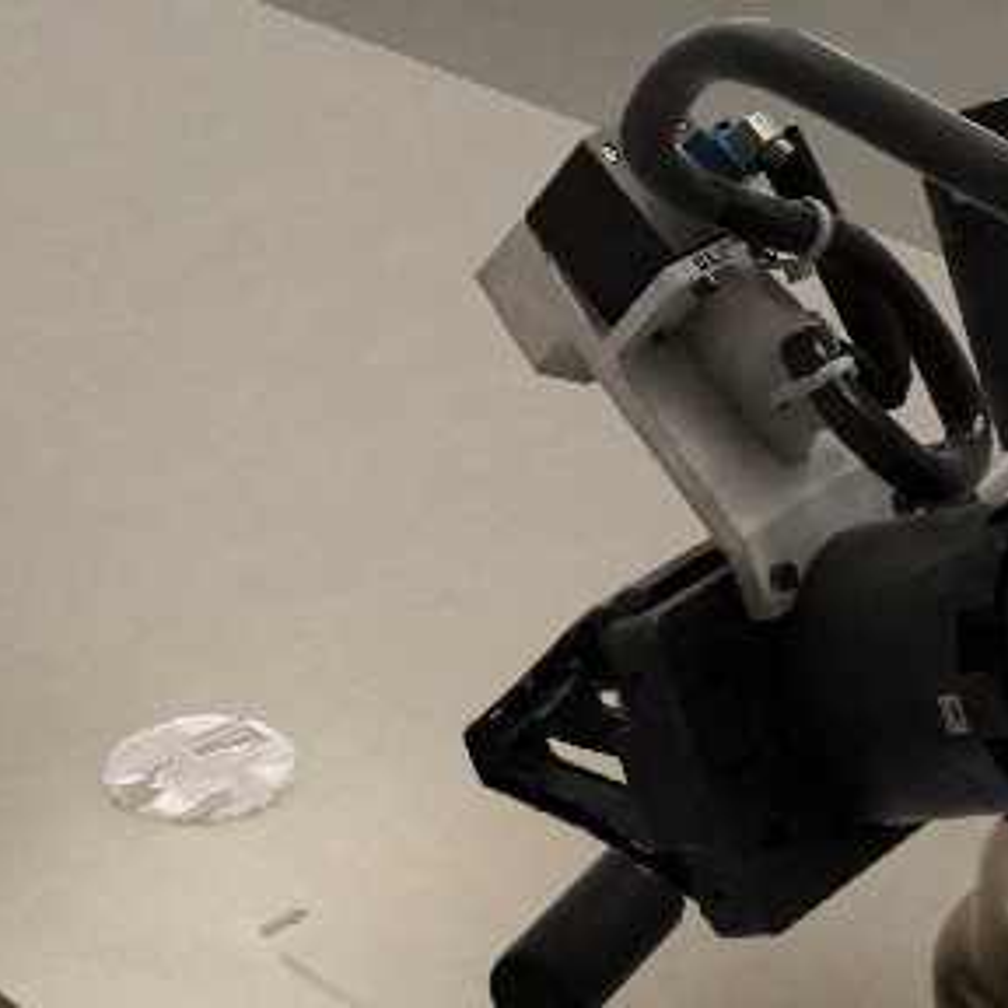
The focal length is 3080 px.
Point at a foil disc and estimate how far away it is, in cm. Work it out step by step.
Position in the image: (257, 768)
Edge pixels: (105, 768), (297, 768)
Span in the image = 297 - 105 = 192 px
Physical span ≈ 7.9 cm
Distance = focal length * physical span / span in the image = 3080 * 7.9 / 192 = 126.7 cm
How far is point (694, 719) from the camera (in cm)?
55.3
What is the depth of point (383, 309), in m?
1.698
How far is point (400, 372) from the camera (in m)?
1.626
